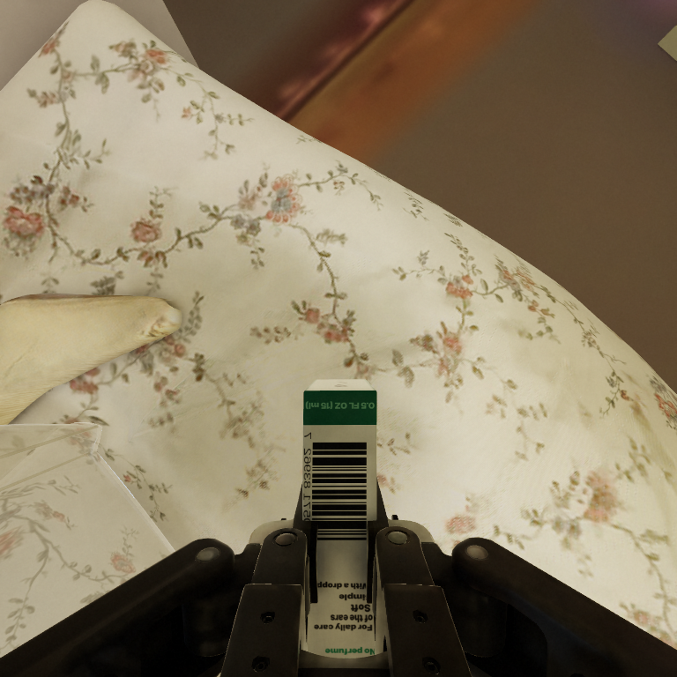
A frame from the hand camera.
* **which farther the cream cloth at (93,337) or the spot at (164,50):** the spot at (164,50)
* **which farther the spot at (648,484) or the spot at (357,543):** the spot at (648,484)
* **which farther the spot at (68,370) or the spot at (352,597):** the spot at (68,370)
